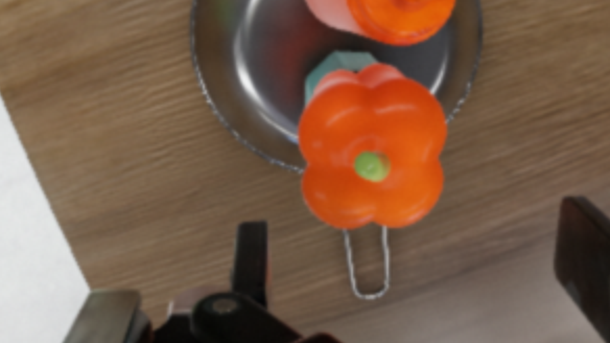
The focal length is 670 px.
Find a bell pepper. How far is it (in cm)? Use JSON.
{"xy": [372, 157], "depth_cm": 17.4}
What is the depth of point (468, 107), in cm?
31.1
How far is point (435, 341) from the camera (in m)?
0.352
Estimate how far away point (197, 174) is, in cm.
32.3
